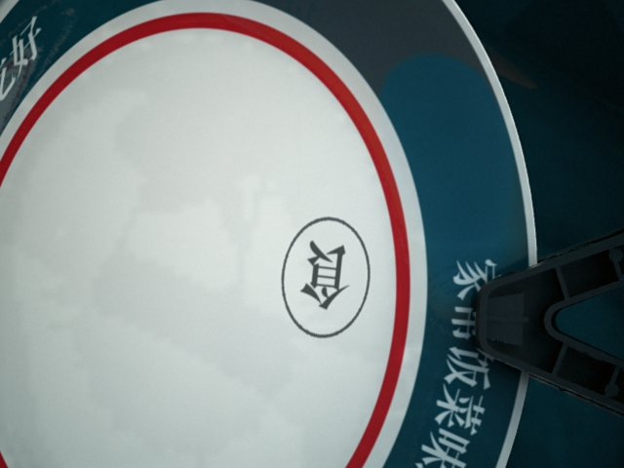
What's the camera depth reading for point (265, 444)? 517 mm
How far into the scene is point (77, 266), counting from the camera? 479 mm
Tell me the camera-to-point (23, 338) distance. 471 mm
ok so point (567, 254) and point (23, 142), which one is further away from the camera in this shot point (567, 254)
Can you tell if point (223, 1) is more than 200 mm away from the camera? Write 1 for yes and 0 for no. 1
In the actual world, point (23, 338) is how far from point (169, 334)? 38 mm
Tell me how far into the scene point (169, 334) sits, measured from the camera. 497 mm
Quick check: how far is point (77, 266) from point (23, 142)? 29 mm
